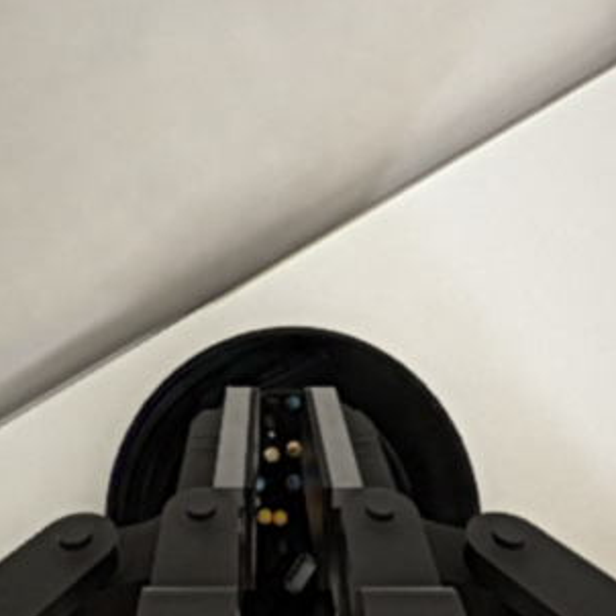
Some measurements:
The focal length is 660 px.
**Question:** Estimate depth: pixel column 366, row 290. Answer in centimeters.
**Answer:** Roughly 24.8 cm from the viewpoint.

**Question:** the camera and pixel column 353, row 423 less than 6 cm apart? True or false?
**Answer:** false

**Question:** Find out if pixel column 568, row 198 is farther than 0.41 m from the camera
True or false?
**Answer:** false

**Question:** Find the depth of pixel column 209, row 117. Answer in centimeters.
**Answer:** 15.9 cm from the camera.

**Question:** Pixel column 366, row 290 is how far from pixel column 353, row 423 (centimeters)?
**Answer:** The distance is about 11.4 cm.

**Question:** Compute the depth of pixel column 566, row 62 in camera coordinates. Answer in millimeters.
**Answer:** It's roughly 275 mm from the lens.

